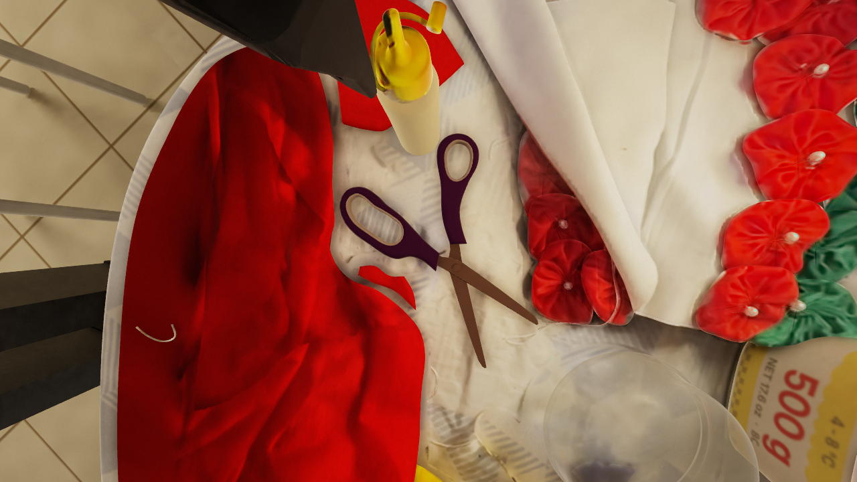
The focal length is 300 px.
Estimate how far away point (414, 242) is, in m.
0.246
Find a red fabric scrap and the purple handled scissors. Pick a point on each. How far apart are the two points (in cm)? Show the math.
Red fabric scrap: at (400, 288), depth ≈ 25.3 cm
Purple handled scissors: at (456, 235), depth ≈ 24.7 cm
Gap across the image ≈ 6.6 cm
Depth gap = 25.3 − 24.7 = 0.6 cm
Straight-line distance = √(gap across the image² + depth gap²) = √(6.6² + 0.6²) = 6.6 cm
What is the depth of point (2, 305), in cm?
27.1
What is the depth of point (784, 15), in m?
0.203
